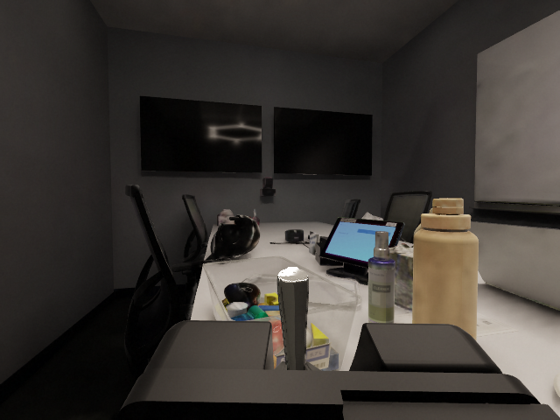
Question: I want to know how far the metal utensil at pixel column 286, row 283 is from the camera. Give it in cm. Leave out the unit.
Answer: 16.3

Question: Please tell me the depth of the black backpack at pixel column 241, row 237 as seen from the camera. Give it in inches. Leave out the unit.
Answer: 44.9

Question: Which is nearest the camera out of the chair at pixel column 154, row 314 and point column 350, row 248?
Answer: point column 350, row 248

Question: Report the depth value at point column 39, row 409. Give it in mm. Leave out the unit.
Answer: 1304

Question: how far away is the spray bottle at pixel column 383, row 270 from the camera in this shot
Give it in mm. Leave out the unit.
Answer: 509

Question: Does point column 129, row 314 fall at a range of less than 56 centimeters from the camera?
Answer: no

